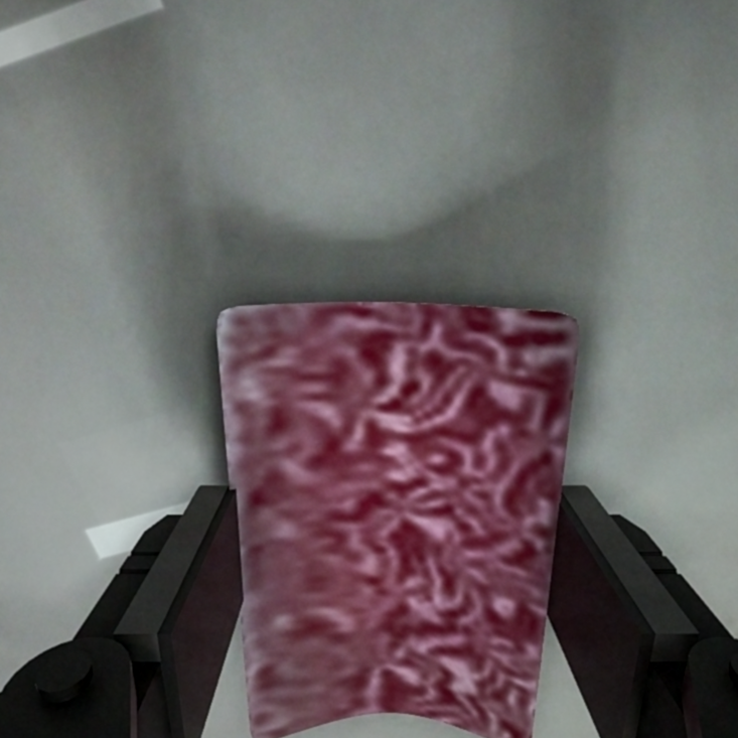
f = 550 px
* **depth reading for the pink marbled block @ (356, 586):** 4.2 inches
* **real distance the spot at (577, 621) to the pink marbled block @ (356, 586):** 1.6 inches
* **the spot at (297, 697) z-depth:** 4.3 inches
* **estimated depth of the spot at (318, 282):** 3.7 inches
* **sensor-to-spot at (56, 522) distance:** 4.3 inches
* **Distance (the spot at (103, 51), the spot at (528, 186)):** 2.7 inches
